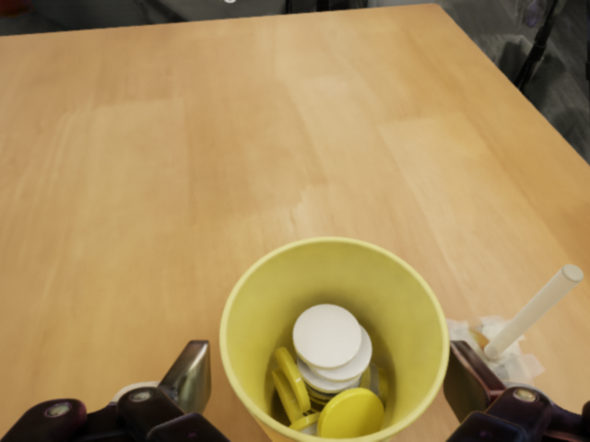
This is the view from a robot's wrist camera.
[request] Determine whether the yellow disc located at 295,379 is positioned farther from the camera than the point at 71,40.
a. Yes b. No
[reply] b
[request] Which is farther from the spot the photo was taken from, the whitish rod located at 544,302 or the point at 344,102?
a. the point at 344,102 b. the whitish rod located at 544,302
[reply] a
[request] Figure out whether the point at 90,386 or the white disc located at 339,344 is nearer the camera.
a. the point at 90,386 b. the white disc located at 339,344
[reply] b
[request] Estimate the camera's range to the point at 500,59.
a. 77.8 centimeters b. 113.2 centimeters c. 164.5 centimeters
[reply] c
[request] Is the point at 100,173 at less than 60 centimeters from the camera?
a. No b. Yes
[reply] b
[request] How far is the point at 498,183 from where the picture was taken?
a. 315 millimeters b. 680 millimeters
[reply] a
